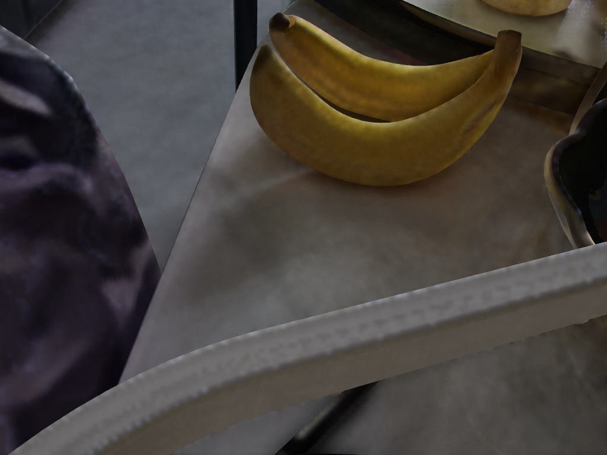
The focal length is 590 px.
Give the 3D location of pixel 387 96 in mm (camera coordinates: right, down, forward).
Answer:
(47, -72, 325)

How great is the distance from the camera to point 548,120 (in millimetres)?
359

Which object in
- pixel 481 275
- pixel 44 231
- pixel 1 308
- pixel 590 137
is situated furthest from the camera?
pixel 590 137

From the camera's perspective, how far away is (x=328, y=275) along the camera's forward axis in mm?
271

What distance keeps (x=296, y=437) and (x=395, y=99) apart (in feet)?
0.628

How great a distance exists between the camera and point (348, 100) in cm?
33.5

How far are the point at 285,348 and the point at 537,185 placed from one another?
0.751 ft

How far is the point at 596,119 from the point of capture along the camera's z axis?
9.83 inches

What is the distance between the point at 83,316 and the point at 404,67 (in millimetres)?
213

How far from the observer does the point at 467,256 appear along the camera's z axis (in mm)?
284

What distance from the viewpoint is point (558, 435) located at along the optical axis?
229mm

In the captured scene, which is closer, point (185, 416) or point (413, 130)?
point (185, 416)

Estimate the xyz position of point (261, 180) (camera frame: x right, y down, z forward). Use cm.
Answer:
(-2.2, -2.5, 30.8)

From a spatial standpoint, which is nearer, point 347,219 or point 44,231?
point 44,231

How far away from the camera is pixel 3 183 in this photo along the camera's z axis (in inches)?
8.05

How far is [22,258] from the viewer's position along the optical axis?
0.652 ft

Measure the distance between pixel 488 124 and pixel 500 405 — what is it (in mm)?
131
